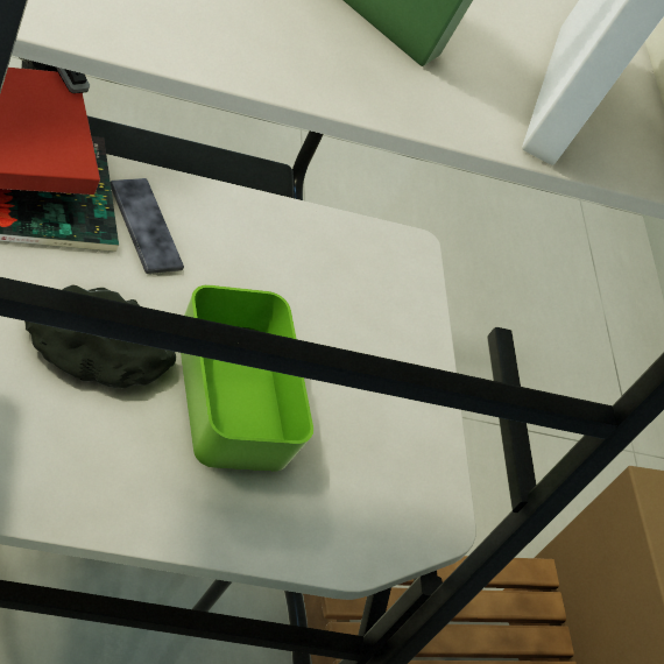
Input: Would the dark rectangular slab located at (150, 224) be farther from the viewpoint than the white book located at (587, 50)? (Y/N)
Output: Y
Input: Would the surface at (223, 559) be farther from the viewpoint than the surface at (472, 610)? (Y/N)
Output: N
Input: Would the surface at (285, 35) be farther from the viewpoint than the surface at (474, 251)? (Y/N)
Output: N
Input: Would the surface at (656, 174) be farther from the viewpoint than the surface at (245, 227)? (Y/N)
Output: N
Input: So how far away from us is the surface at (169, 299) in this picture in metres?
Output: 1.39 m
Input: Any idea how far the white book located at (587, 50) is from the dark rectangular slab located at (150, 224) in metres?
Output: 0.67 m
Input: distance from the surface at (285, 35) to the surface at (474, 251) in metres?
Output: 1.85 m
Input: Can you measure the surface at (169, 299) to the surface at (245, 227) in metres?
Output: 0.14 m
